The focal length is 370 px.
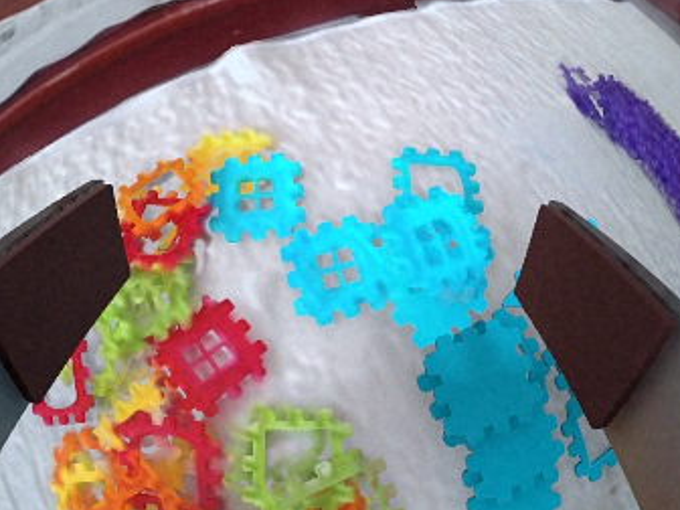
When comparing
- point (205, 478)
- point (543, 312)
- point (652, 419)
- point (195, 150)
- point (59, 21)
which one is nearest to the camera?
point (652, 419)

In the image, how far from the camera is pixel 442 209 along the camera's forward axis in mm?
203

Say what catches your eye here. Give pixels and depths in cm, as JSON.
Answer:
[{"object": "white patterned sheet", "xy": [79, 15], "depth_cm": 51.0}, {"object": "cyan window tile", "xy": [288, 217], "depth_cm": 20.6}, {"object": "red window tile", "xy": [233, 373], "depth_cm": 17.2}]

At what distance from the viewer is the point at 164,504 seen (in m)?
0.14

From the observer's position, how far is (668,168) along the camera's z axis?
223mm

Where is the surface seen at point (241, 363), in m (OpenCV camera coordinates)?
(-0.048, 0.053, 0.174)

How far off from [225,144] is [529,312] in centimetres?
20.8

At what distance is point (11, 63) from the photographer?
46.8 centimetres

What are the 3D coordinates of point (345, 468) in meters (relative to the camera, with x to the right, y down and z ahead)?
(0.003, 0.094, 0.147)

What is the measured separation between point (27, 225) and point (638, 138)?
0.37 metres

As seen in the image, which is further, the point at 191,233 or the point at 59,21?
the point at 59,21

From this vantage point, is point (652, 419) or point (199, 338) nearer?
point (652, 419)

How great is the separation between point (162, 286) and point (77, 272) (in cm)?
14.1

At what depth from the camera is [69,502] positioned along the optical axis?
0.14 metres

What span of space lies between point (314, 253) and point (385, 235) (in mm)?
39

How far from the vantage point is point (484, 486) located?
0.15 meters

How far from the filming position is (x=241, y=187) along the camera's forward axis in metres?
0.21

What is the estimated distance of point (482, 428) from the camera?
153 millimetres
